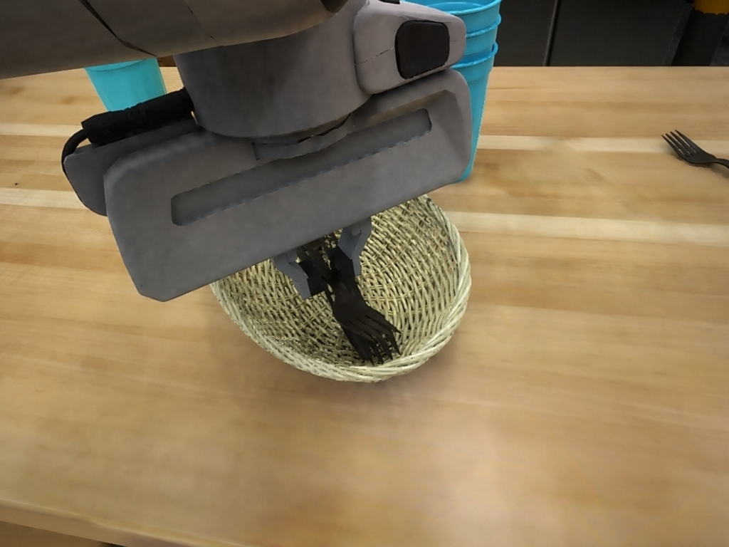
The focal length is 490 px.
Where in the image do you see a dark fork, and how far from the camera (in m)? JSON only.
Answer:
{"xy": [693, 158], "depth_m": 0.455}

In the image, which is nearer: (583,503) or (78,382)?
(583,503)

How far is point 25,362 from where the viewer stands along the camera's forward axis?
1.139 feet

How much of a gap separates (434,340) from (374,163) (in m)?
0.101

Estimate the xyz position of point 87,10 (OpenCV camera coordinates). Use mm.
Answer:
(-57, -54, 100)

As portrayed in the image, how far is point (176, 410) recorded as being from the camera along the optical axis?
310mm

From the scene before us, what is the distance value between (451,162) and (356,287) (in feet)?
0.366

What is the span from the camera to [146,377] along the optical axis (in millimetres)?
330

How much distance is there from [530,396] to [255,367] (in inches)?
6.96

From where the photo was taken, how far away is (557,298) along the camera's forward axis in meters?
0.351

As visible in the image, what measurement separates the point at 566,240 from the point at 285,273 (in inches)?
9.28

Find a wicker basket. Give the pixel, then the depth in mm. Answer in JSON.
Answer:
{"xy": [293, 352], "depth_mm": 268}

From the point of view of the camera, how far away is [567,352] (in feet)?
1.043

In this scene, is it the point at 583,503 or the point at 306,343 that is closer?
the point at 583,503

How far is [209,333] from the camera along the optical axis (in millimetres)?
353

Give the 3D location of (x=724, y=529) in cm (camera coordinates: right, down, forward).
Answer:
(17.6, 12.5, 23.9)

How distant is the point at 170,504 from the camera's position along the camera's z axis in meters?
0.269

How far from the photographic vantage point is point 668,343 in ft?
1.040

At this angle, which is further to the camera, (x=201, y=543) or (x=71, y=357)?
(x=71, y=357)
